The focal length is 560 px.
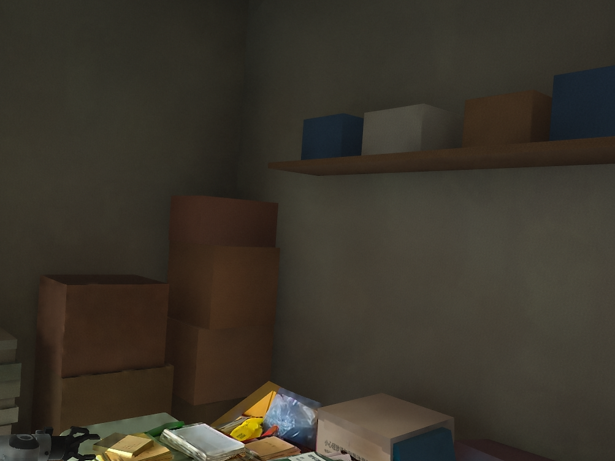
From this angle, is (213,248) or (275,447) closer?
(275,447)

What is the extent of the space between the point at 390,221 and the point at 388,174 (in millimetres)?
231

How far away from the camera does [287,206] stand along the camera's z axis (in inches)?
129.15

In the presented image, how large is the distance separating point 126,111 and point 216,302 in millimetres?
1231

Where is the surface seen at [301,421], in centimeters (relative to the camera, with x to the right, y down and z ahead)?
(-2.5, 84.6, 245.5)

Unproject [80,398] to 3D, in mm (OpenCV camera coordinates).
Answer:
(-1054, 781, 2538)

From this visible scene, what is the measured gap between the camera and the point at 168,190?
336.9 cm

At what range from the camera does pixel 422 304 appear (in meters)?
2.525

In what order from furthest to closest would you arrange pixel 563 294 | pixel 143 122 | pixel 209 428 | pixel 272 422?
pixel 143 122, pixel 272 422, pixel 209 428, pixel 563 294

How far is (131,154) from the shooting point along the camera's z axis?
3204 mm

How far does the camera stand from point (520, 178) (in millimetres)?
2210

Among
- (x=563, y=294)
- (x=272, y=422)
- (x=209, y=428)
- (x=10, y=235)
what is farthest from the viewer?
(x=10, y=235)

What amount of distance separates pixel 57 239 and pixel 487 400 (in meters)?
2.278

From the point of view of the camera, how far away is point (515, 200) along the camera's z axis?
7.277 ft

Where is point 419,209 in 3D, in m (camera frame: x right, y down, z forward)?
(0.512, -0.097, 2.564)

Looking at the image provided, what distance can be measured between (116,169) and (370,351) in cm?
173.8

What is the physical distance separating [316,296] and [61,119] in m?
1.671

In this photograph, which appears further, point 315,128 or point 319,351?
point 319,351

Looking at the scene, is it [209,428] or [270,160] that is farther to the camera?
[270,160]

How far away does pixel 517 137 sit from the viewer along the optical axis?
74.11 inches

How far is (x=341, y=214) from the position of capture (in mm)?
2940

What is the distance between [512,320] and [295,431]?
3.389 feet

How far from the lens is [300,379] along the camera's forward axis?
10.246 feet
